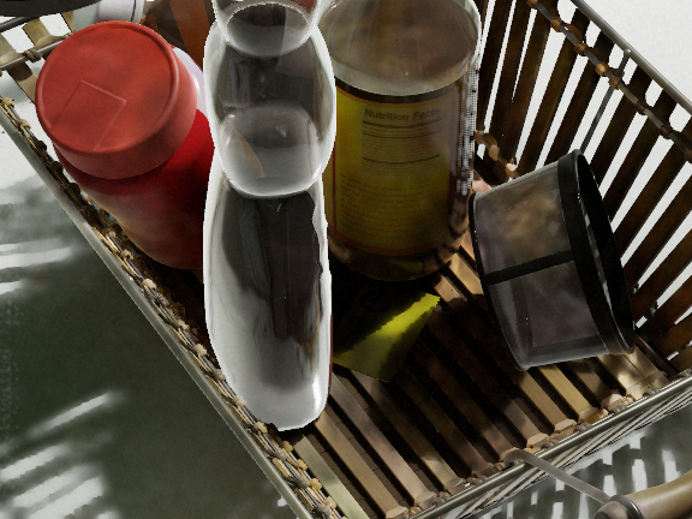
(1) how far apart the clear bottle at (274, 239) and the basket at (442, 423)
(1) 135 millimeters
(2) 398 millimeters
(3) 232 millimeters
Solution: 1
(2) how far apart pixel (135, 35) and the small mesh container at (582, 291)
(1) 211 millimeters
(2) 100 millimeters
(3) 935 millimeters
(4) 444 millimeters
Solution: 1
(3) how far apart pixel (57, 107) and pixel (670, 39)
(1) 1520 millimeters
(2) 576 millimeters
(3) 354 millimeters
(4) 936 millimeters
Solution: 3
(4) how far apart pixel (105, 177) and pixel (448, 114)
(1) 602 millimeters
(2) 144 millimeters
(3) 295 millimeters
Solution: 2
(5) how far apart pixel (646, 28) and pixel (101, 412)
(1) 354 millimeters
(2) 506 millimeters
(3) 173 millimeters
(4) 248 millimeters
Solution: 1
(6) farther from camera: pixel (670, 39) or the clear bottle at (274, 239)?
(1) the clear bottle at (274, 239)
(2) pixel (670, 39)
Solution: 2
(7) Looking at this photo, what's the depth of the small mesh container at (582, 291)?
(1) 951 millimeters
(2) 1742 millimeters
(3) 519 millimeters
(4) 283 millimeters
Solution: 1
